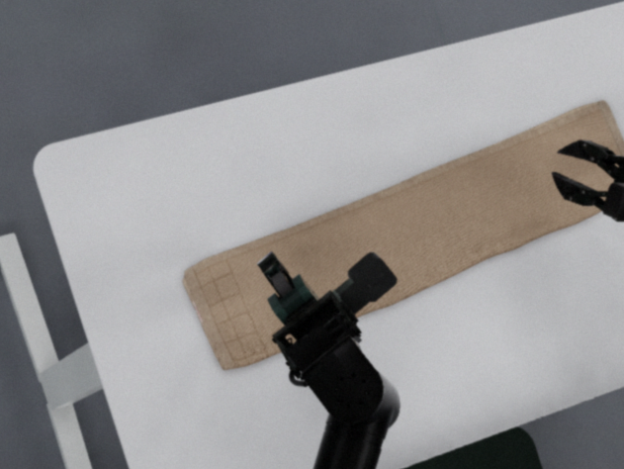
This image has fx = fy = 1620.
How far away does the spot at (222, 413) sit from the point where this was shot? -> It's about 2.30 metres away.
What's farther from the viewpoint: the spot at (85, 436) or the spot at (547, 384)? -> The spot at (85, 436) lies farther out.
Which of these two is further from the camera: the spot at (206, 100), the spot at (120, 226)? -> It would be the spot at (206, 100).
Has the spot at (13, 348) got more than 5 metres of space between it and the camera? Write 1 for yes and 0 for no. -> 0
what is distance of the spot at (590, 449) to the camera -> It's roughly 3.37 metres from the lens.
